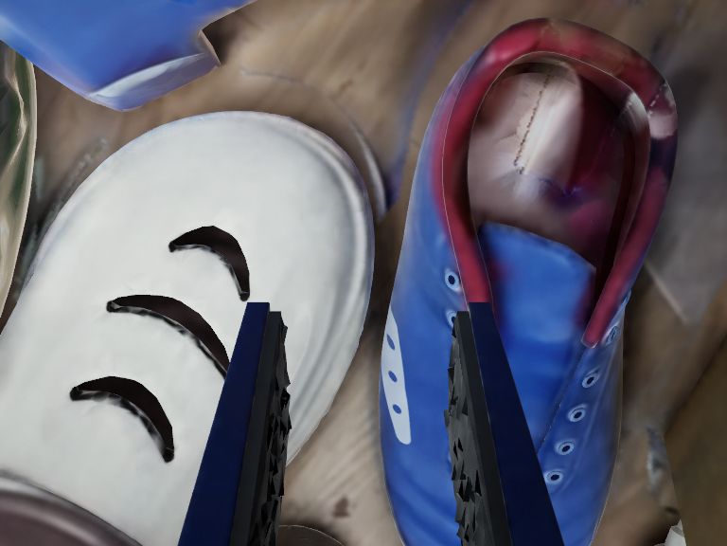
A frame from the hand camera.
The remaining forward travel before the fingers are even with the spot at (x=346, y=536) is 11.1 centimetres.
To grasp the spot at (x=320, y=260), the jaws have to slide left.
The distance from the fingertips to the spot at (x=161, y=22) is 15.3 centimetres.
With respect to the gripper tips, the lateral displacement of the spot at (x=346, y=536) is 0.8 centimetres to the left.
